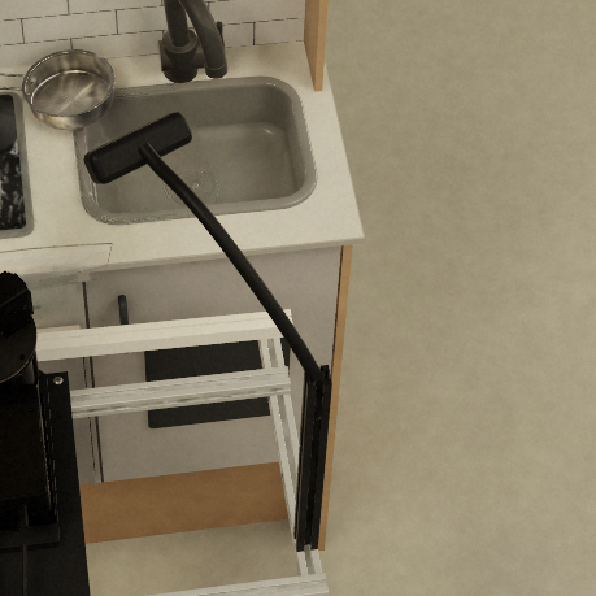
nearest to cam (the point at column 509, row 571|the silver metal pan @ column 75, row 75) ... The silver metal pan @ column 75, row 75
line length the point at column 414, row 390 to the silver metal pan @ column 75, row 75 ... 0.81 m
the point at column 316, row 149 compared to the point at column 414, row 390, nearer ... The point at column 316, row 149
